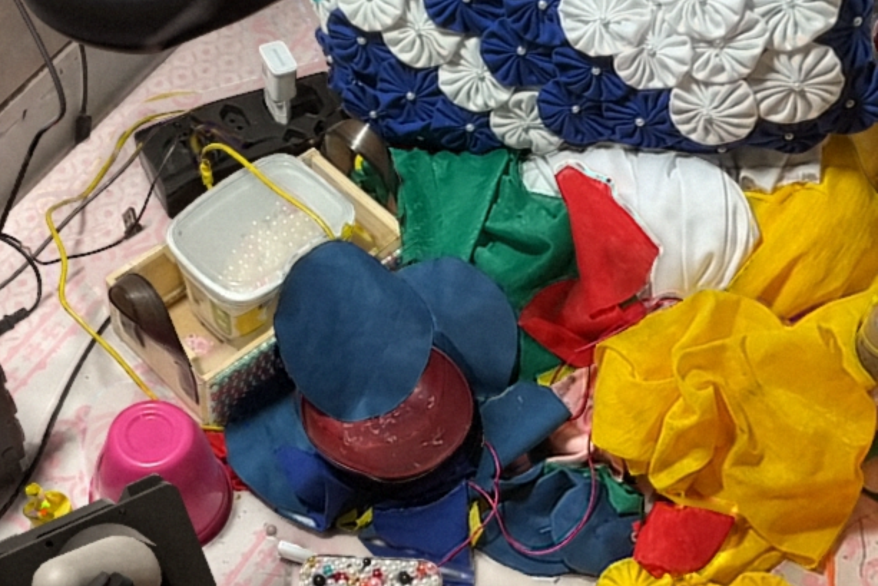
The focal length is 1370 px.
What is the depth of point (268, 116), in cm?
107.6
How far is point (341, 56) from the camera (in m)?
1.007
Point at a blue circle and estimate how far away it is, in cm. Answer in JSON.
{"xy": [360, 304], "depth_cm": 92.2}
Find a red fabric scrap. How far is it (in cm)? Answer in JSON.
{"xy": [593, 304], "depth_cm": 91.0}
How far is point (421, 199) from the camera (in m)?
0.984
